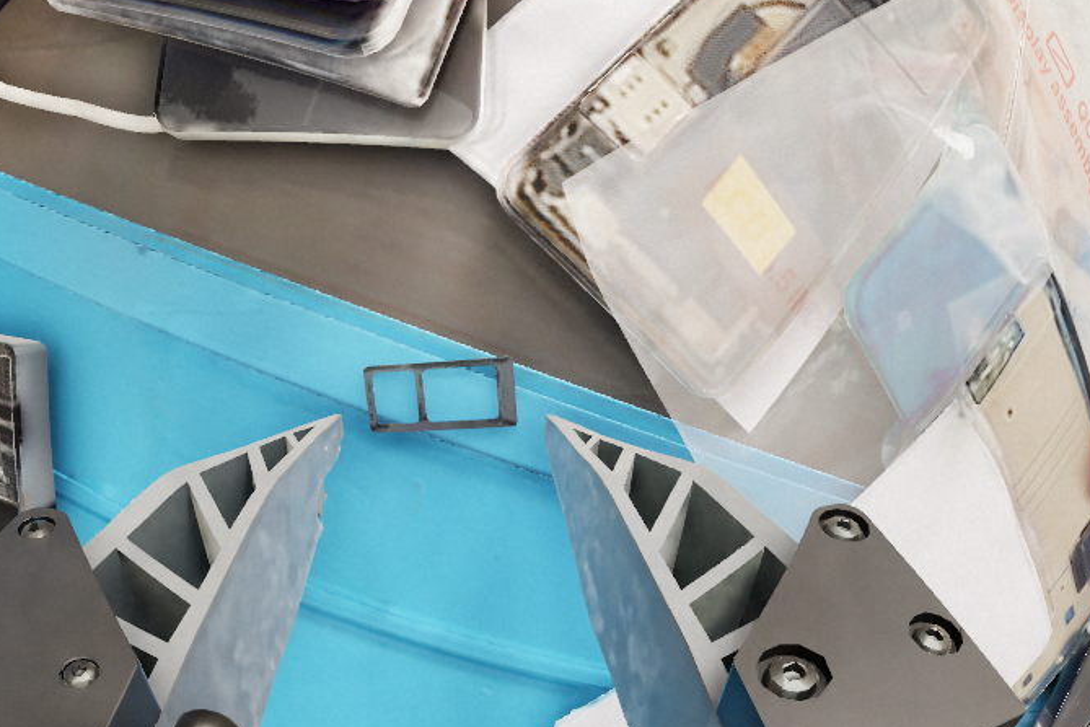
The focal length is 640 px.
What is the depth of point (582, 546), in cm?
9.0
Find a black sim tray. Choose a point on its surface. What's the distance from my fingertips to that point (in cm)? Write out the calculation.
Where the fingertips would meet: at (443, 426), depth: about 11.8 cm
Black sim tray: at (504, 387), depth: about 13.0 cm
Ahead = object depth - fingertip depth = 13.0 - 11.8 = 1.2 cm
Right of the fingertips: about 1.2 cm
Down from the fingertips: about -0.6 cm
Distance = sqrt(ahead^2 + right^2 + down^2) = sqrt(1.2^2 + 1.2^2 + (-0.6)^2) = 1.8 cm
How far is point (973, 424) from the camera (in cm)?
13.2
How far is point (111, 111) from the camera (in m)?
0.124
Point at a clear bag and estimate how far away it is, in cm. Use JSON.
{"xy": [800, 250], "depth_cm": 12.2}
